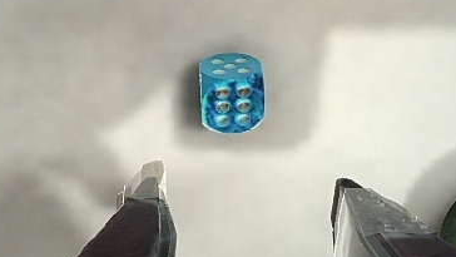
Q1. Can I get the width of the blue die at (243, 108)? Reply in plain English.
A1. The blue die at (243, 108) has a width of 12 millimetres.

